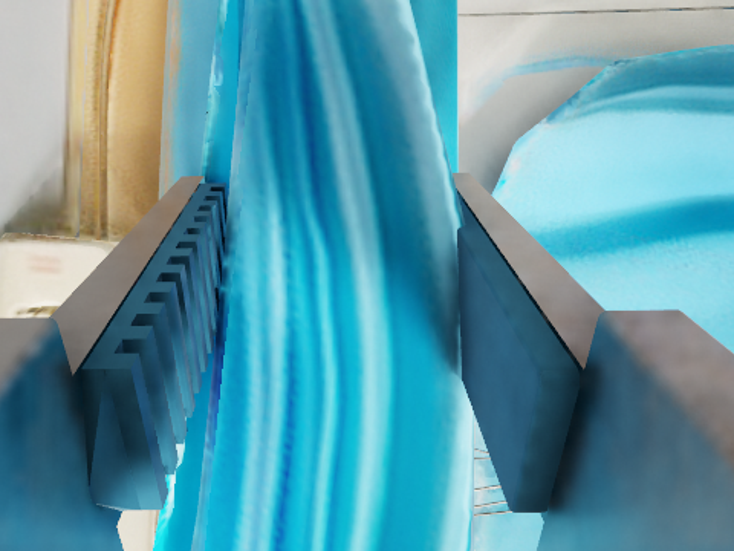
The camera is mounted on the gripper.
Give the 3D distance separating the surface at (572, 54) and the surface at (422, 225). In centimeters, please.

14.5

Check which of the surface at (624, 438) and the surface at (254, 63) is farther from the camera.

surface at (254, 63)

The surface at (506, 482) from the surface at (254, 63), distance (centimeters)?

5.9

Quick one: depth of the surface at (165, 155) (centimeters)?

16.7

